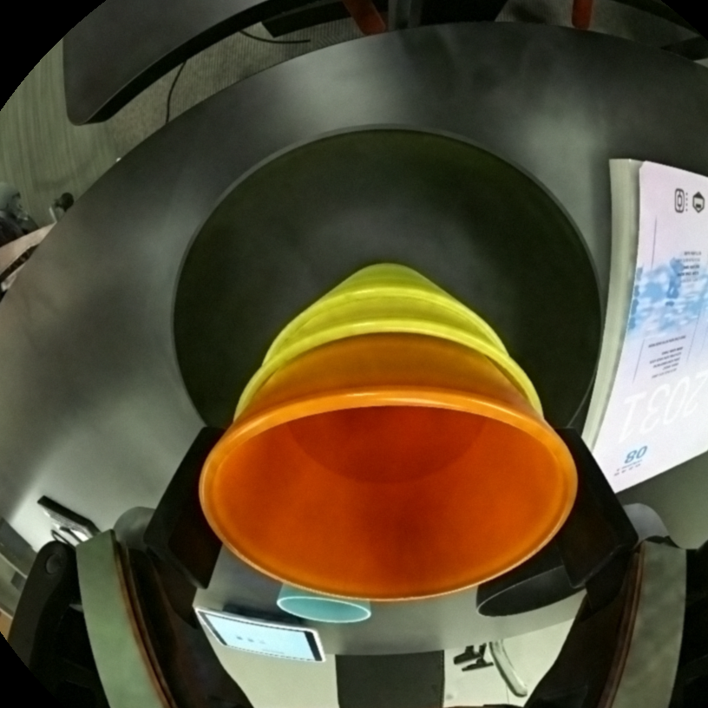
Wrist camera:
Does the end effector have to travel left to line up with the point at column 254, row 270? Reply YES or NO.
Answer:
YES
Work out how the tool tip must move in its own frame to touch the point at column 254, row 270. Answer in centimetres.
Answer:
6.1 cm to the left, 3.2 cm up and 6.8 cm forward
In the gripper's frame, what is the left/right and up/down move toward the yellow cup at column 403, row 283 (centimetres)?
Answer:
0.3 cm to the right and 4.0 cm up
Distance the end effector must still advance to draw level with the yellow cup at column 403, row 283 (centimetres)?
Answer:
1.0 cm
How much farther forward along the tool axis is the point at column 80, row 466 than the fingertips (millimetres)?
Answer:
90 mm
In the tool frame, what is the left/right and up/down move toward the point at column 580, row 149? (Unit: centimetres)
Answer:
10.1 cm to the right and 10.0 cm up
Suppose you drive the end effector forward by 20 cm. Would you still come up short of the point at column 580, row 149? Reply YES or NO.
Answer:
NO
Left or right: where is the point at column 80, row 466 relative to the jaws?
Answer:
left
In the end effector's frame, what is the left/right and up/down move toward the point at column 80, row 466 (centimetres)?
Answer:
38.0 cm to the left and 17.3 cm down
